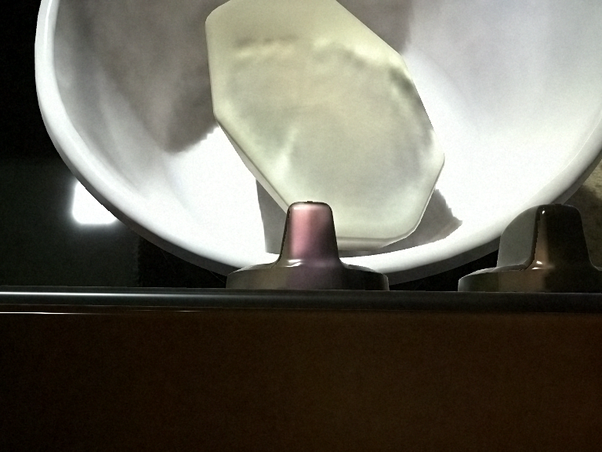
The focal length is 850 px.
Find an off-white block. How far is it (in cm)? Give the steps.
Pixel: (320, 81)
Edge pixels: (244, 165), (405, 62)
Span in the image = sqrt((405 - 244)**2 + (165 - 62)**2) = 191 px
Physical span ~ 9.9 cm
Distance = focal length * physical span / span in the image = 850 * 9.9 / 191 = 44.1 cm
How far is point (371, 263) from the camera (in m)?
0.348
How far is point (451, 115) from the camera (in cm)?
51.9
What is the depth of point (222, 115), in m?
0.425
